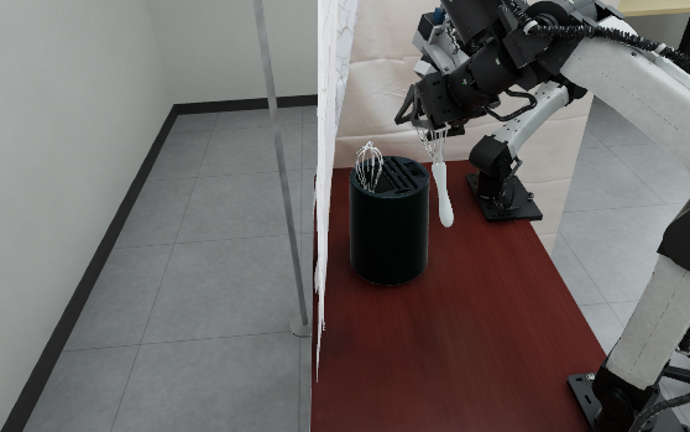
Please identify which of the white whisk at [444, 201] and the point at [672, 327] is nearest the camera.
the point at [672, 327]
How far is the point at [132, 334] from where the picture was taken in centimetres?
about 187cm
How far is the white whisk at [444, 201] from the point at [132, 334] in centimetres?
about 156cm
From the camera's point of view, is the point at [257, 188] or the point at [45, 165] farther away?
the point at [257, 188]
